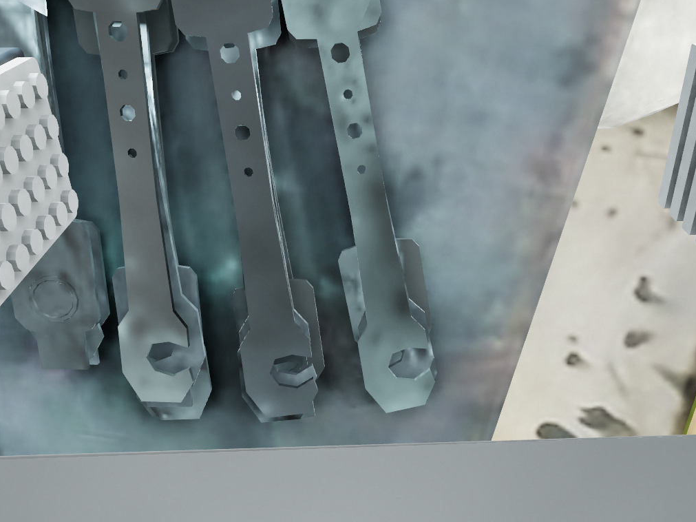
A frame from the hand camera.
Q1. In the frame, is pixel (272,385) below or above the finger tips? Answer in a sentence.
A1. In the frame, pixel (272,385) is below the finger tips.

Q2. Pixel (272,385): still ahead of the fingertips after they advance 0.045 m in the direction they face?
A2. Yes.

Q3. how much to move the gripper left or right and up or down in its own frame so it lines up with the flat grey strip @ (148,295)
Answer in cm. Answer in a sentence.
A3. Aligning the claw with the flat grey strip @ (148,295) in the end effector's frame takes 7.2 cm left and 8.7 cm down.

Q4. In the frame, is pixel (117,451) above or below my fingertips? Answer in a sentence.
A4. Pixel (117,451) appears below the fingertips in the frame.

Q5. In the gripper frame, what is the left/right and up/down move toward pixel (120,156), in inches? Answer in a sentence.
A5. To center pixel (120,156) on the tool axis, the gripper moves 3.0 in left and 1.7 in down.

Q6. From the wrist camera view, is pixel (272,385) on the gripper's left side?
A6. Yes.

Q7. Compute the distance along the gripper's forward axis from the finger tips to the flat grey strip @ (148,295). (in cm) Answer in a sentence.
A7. Counting only the direction the gripper points, the flat grey strip @ (148,295) is ahead of the jaw tips by 8.9 cm.

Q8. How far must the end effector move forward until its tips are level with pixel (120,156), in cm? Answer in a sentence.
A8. Pixel (120,156) lies ahead of the gripper tips, along the gripper axis, by 9.9 cm.

